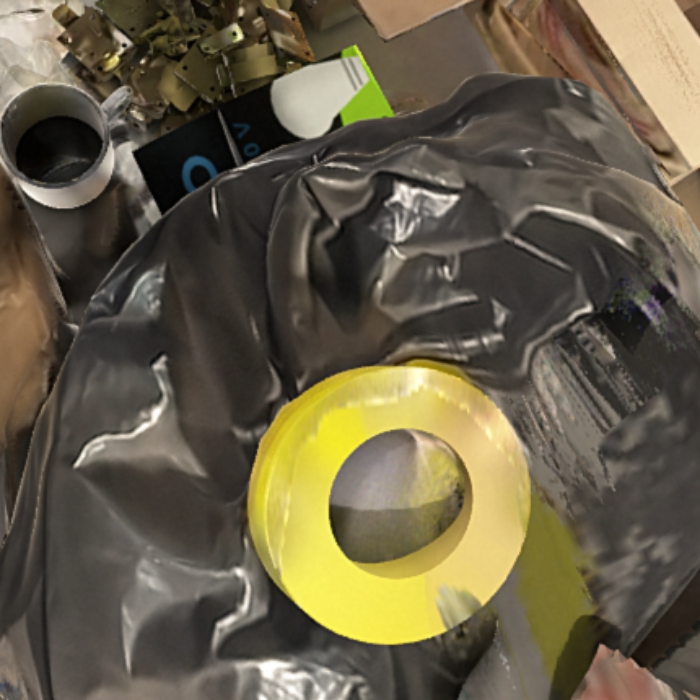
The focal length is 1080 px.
* **the brass latch seen at <129, 5> depth value (meters):** 0.86
* **the yellow tape roll seen at <303, 528> depth (meters):** 0.56
* **point <435, 453> depth (from camera) (meters):** 0.58
* **range the brass latch seen at <129, 5> to the yellow tape roll seen at <303, 528> (meters):** 0.50
* **front-most of point <453, 127>, point <557, 220>:** point <557, 220>
* **point <482, 360> depth value (meters):** 0.61
* **point <88, 401> depth value (meters):** 0.65
* **point <585, 280> camera range (meters):** 0.59
